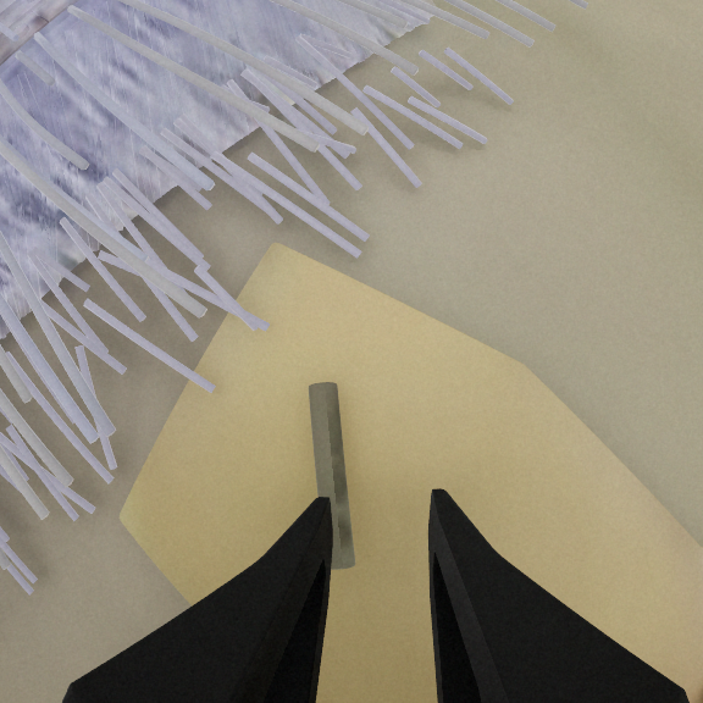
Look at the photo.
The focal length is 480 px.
Q: If the hand keeps moving straight where it points, how far until the fingertips are level with the grey rod at 336,488? Report lengths in millimeters. Digits only.
A: 10
Q: Which do the jaws come closer to, point 210,409 or point 231,136?
A: point 210,409
Q: According to the camera on the gripper, do we move up or down to point at point 372,355?
A: up
Q: What's the left-right separation from the fingertips to the grey rod at 336,488? Report lengths in millimeters. Digits only. Count right as positive.
A: -12
